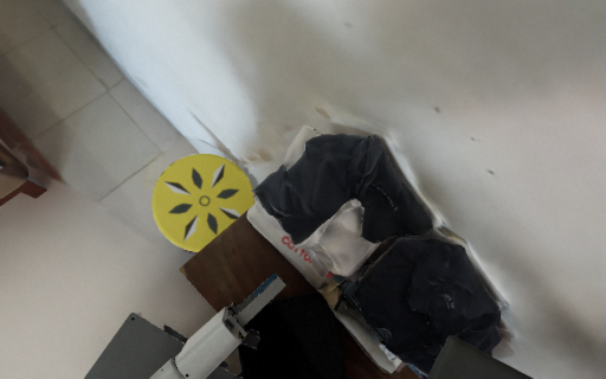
As for the spot at pixel (472, 336) and the spot at pixel (318, 354), the farther away is the spot at pixel (318, 354).
The picture puts the black crumpled clothing at (406, 284) at a depth of 72.1 cm.
The camera is separated from the spot at pixel (315, 374) by 82.6 cm.
A string stretched from the spot at pixel (180, 346) to the black crumpled clothing at (406, 284) would measure 110.4 cm.
